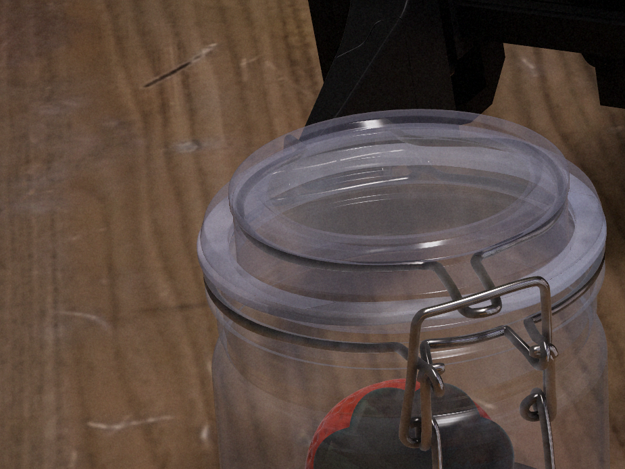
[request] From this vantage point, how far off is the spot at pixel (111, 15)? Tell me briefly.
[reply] Estimated at 90.2 cm.
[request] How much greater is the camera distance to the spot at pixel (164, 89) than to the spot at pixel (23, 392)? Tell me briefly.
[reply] 16.9 cm behind.
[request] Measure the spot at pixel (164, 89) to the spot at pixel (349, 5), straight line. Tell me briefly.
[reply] approx 15.6 cm
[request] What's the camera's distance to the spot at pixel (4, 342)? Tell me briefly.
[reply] 69.7 cm from the camera.
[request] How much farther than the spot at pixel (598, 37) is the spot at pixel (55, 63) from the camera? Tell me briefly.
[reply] 19.4 cm farther.
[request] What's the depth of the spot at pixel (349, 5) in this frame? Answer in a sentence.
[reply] The spot at pixel (349, 5) sits about 69.6 cm away.
